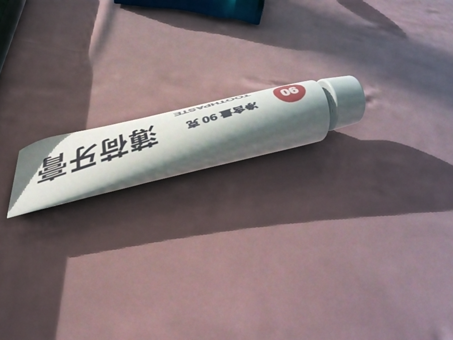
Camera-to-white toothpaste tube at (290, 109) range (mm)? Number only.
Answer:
181
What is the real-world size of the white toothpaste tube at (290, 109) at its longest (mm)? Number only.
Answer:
154
